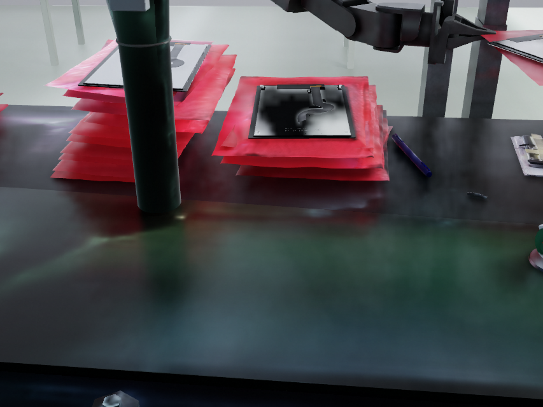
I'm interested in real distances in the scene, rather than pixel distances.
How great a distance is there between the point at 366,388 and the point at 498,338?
0.481 feet

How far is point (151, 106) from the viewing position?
738 mm

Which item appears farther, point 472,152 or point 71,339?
point 472,152

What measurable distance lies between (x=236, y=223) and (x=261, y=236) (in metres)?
0.044

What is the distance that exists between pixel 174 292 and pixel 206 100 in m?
0.322

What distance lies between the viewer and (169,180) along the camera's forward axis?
79.2 centimetres

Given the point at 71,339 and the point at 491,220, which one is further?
the point at 491,220

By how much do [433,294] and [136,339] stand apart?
0.305 m

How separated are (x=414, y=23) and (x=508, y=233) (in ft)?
1.434

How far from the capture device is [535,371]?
1.827 feet

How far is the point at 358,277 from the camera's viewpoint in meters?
0.684

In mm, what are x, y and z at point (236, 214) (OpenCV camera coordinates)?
(-45, 14, 808)

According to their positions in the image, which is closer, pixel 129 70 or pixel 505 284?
pixel 505 284

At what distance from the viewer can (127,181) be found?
0.889m

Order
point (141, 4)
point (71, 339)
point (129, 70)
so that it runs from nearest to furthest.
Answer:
point (71, 339) < point (141, 4) < point (129, 70)

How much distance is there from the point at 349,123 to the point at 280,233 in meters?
0.219

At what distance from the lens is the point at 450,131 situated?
1052mm

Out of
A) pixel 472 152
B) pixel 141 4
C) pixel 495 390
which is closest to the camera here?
pixel 495 390

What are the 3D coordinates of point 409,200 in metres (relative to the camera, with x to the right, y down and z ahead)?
(0.184, -0.005, 0.840)

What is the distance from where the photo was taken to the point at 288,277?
68.5 centimetres

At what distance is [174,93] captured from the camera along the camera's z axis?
2.707ft

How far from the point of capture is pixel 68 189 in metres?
0.873

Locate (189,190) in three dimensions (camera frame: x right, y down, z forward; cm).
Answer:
(-11.3, -1.8, 86.9)
